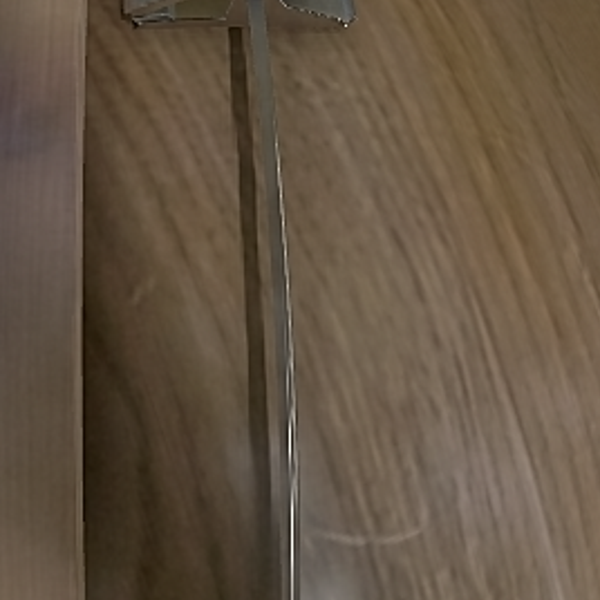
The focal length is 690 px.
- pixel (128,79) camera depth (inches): 5.4
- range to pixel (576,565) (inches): 5.2
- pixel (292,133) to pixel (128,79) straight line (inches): 1.4
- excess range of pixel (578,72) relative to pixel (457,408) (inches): 1.1
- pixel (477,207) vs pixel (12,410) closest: pixel (12,410)
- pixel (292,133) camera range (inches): 5.6
